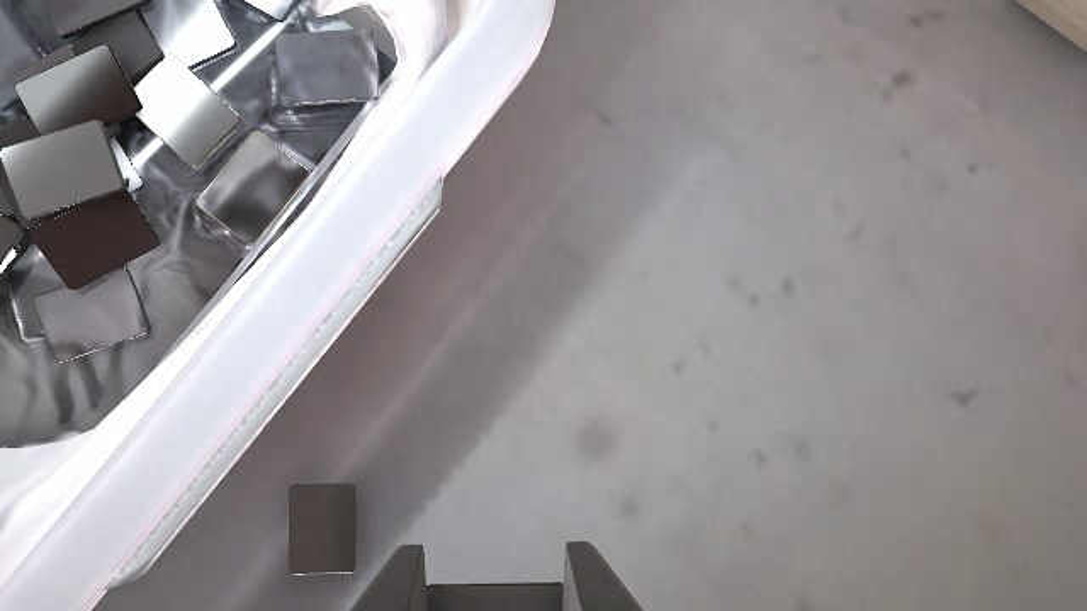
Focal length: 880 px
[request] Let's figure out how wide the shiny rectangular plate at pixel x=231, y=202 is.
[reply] roughly 1.8 centimeters
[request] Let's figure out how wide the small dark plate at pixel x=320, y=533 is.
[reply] roughly 1.4 centimeters
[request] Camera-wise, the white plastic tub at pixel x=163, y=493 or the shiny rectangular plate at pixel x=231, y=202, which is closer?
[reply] the white plastic tub
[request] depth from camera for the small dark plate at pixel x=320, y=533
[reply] roughly 18.1 centimeters
